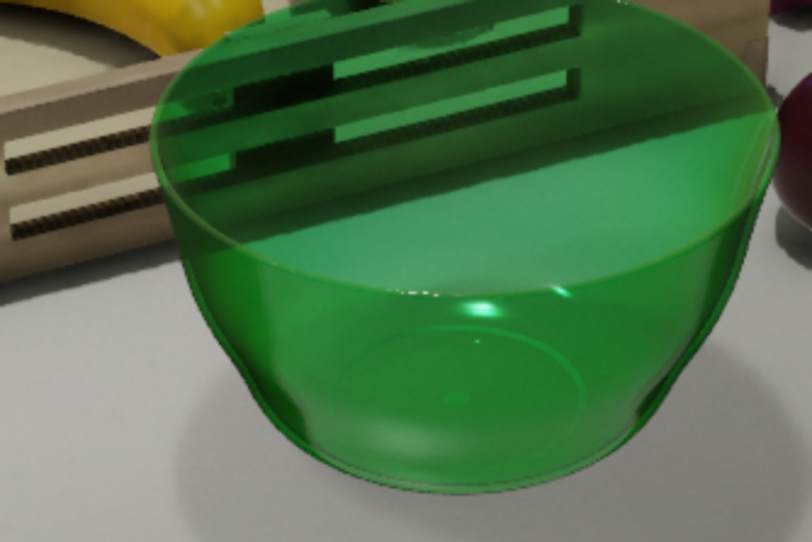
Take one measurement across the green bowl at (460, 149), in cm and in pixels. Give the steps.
Physical span ≈ 13.3 cm
Edges: (178, 247), (748, 247)
Apparent span = 748 - 178 = 570 px
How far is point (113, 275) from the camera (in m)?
0.895
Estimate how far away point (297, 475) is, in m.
0.817
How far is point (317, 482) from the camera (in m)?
0.815
